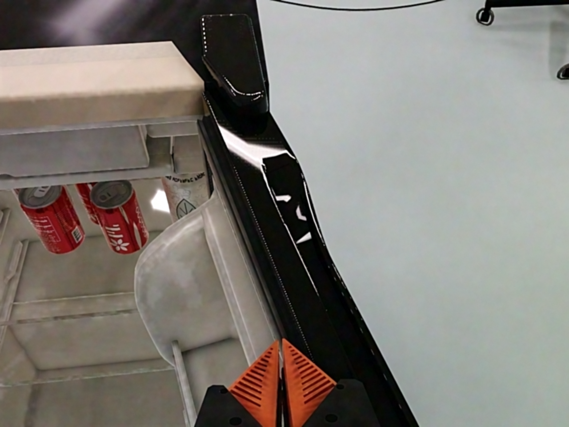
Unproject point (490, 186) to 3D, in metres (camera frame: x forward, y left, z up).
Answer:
(1.363, -0.546, 0.072)

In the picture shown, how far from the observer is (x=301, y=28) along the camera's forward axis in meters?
1.857

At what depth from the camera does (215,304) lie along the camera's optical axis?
35.2 cm

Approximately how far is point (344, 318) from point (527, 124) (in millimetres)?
1491

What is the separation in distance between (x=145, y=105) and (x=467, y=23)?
1.857 metres

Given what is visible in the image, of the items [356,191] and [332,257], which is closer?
[332,257]

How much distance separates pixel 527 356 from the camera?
1.056 m

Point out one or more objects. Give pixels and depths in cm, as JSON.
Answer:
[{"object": "red soda can", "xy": [111, 212], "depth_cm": 63.4}]

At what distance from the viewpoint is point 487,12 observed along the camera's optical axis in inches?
72.11

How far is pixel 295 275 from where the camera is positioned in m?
0.218

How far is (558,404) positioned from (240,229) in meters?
0.995

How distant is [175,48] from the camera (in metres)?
0.327

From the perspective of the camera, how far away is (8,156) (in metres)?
0.429

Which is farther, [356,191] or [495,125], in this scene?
[495,125]

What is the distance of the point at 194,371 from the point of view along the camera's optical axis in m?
0.378

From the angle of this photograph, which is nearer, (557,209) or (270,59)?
(557,209)

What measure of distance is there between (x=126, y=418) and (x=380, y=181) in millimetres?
834

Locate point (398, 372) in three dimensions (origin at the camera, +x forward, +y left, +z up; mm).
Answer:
(1033, -228, -319)
